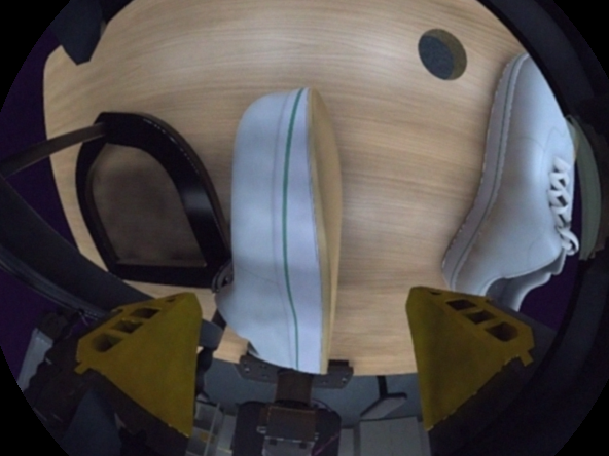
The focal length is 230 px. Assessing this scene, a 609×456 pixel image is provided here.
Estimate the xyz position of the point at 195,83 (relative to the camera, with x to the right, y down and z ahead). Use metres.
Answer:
(-0.098, -0.129, 0.162)

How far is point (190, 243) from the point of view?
0.821 ft

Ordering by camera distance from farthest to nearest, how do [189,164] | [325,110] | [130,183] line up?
[130,183] → [189,164] → [325,110]

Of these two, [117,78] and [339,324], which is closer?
[117,78]

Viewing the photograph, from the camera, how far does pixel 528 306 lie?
69.7 centimetres

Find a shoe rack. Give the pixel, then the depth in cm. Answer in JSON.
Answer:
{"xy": [70, 274], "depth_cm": 5.7}

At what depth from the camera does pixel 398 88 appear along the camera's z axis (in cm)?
15.2

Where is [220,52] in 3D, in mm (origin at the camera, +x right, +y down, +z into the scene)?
(-73, -150, 147)

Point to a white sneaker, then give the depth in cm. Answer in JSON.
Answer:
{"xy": [276, 240], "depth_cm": 11.5}

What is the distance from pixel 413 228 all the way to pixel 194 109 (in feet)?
0.79

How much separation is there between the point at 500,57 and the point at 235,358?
23.43 inches

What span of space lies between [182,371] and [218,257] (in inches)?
6.95

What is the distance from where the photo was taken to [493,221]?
0.484 ft

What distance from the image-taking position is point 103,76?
0.15 metres

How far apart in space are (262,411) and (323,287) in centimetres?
28.6

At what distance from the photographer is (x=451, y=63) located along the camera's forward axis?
0.53 m

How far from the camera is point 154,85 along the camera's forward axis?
161 mm

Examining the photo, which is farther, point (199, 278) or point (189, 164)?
point (199, 278)

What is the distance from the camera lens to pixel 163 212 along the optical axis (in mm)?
232
